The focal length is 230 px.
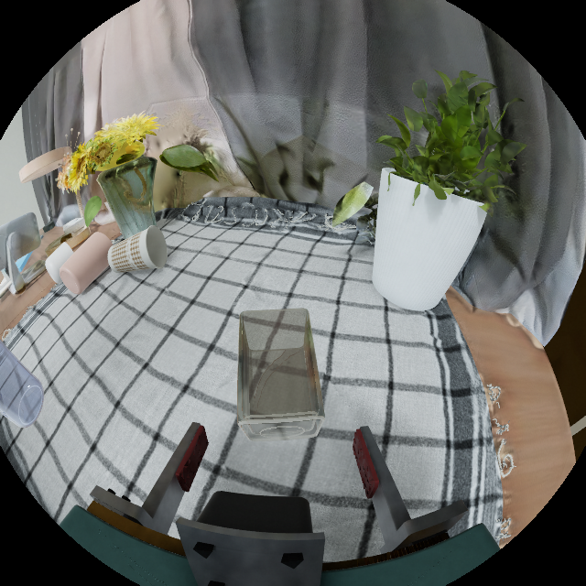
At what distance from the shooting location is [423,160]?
7.10 inches

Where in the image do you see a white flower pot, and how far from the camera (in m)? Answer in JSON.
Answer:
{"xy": [439, 229], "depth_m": 0.188}

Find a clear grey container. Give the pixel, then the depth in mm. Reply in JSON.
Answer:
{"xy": [283, 344], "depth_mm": 159}

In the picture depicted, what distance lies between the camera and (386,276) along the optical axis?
270mm

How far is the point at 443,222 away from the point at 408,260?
61 millimetres

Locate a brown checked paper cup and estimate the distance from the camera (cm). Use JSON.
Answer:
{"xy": [149, 246], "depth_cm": 35.4}

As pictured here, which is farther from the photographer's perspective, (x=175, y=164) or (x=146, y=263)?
(x=175, y=164)

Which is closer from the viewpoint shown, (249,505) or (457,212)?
(249,505)

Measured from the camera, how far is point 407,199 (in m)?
0.194

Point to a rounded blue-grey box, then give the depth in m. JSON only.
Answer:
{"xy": [40, 269], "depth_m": 0.334}

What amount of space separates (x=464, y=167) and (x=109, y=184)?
0.582m

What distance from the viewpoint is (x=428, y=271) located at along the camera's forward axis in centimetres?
22.4

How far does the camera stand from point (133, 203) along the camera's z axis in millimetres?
375

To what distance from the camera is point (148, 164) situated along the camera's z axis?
0.352m

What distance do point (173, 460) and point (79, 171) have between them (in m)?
0.492

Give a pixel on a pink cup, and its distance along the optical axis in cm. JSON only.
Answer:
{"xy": [90, 258], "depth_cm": 28.2}

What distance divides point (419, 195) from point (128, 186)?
1.639 feet

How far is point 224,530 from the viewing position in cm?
2.3

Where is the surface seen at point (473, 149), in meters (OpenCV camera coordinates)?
(0.168, -0.133, 0.133)

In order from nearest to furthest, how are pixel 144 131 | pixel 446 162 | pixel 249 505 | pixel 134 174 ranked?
1. pixel 249 505
2. pixel 446 162
3. pixel 144 131
4. pixel 134 174

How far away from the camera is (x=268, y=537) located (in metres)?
0.023

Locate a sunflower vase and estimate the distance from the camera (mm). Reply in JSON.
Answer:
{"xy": [140, 175], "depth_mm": 318}

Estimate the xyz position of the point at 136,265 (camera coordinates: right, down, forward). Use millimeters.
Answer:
(-253, -45, 307)
